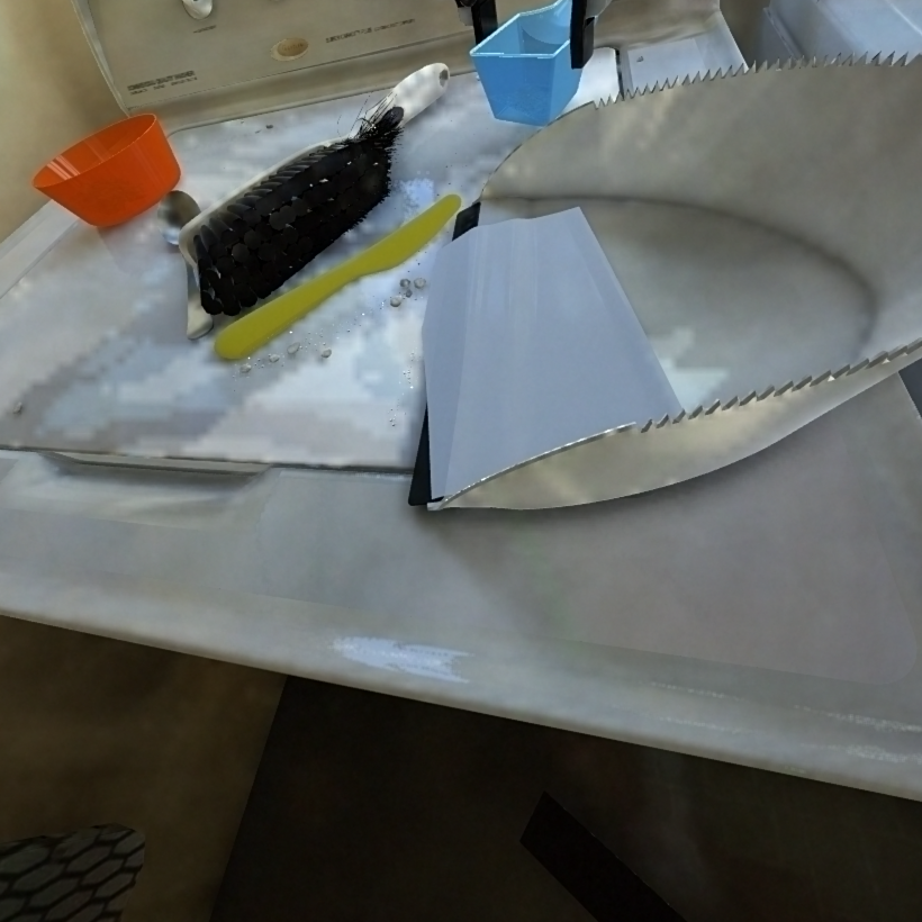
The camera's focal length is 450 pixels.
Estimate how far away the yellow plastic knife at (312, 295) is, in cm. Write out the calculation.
True span ≈ 17.0 cm
Edge pixels: (217, 353), (458, 208)
Span in the image = √((458 − 217)² + (353 − 208)²) = 281 px
Depth = focal length × true span ÷ span in the image = 450 × 17.0 ÷ 281 = 27.2 cm
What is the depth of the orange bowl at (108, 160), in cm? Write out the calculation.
True span ≈ 10.4 cm
Edge pixels: (57, 203), (169, 147)
Span in the image = √((169 − 57)² + (203 − 147)²) = 125 px
Depth = focal length × true span ÷ span in the image = 450 × 10.4 ÷ 125 = 37.4 cm
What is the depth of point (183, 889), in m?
0.76
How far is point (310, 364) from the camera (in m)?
0.24
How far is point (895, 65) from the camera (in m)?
0.17
